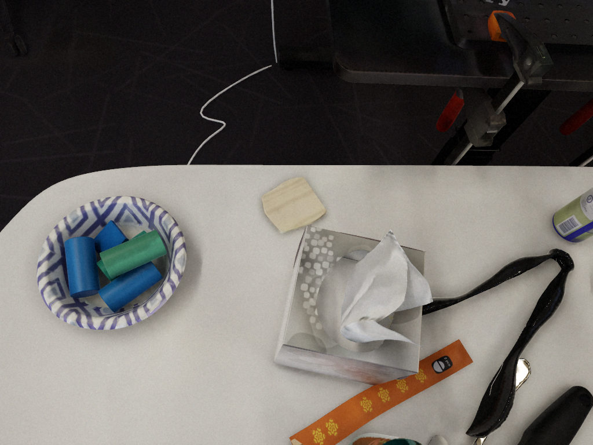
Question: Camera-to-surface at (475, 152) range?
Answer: ~0.74 m

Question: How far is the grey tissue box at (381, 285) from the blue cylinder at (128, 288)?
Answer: ~0.27 m

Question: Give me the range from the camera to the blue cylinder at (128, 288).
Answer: ~0.43 m

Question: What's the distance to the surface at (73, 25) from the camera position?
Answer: ~1.61 m

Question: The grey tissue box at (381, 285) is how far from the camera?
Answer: ~0.31 m

